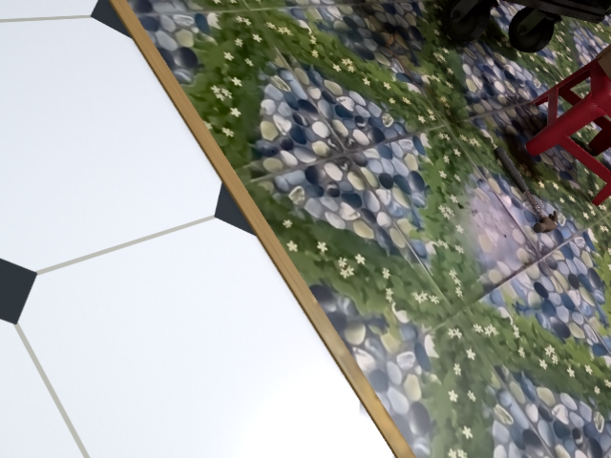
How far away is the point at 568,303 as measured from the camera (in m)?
1.726

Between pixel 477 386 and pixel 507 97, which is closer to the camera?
pixel 477 386

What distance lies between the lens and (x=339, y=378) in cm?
107.9

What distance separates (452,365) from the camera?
1.393m

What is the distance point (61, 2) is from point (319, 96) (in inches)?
24.23

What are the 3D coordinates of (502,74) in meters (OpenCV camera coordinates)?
(0.591, -0.462, 2.185)

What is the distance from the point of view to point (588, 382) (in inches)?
63.20

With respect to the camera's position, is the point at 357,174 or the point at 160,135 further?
the point at 357,174

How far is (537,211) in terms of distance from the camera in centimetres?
184.5

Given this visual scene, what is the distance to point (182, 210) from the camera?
1084mm

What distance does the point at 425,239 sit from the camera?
155.2cm

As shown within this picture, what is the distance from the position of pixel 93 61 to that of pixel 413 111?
0.891 meters

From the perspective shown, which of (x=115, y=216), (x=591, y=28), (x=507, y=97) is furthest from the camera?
(x=591, y=28)

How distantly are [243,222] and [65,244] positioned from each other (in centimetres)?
29.0

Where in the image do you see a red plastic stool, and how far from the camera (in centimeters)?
[585,112], 190.7 centimeters

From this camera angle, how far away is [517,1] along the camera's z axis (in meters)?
1.905

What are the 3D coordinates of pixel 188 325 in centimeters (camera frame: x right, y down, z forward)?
(-15.8, 13.1, 98.3)

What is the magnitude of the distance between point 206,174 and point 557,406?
88.4 cm
